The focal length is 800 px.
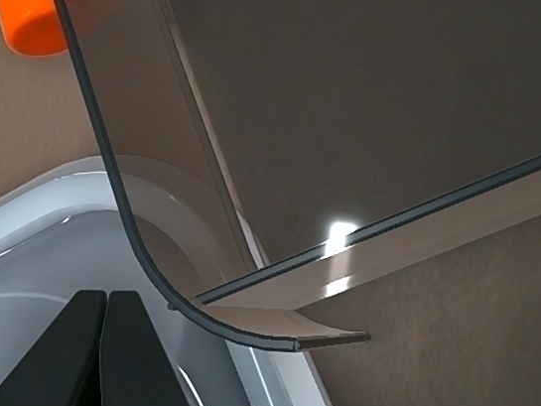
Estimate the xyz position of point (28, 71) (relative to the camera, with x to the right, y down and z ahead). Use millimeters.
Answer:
(-49, -26, 157)

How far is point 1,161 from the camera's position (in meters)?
0.156

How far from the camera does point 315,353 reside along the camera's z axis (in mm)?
133

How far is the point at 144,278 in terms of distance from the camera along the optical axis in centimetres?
14.2

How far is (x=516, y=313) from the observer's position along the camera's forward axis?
0.126 m

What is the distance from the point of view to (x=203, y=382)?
0.448 feet

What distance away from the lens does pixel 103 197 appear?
0.139 metres

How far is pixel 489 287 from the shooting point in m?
0.127

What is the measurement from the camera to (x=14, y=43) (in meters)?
0.123

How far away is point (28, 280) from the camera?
14.9cm
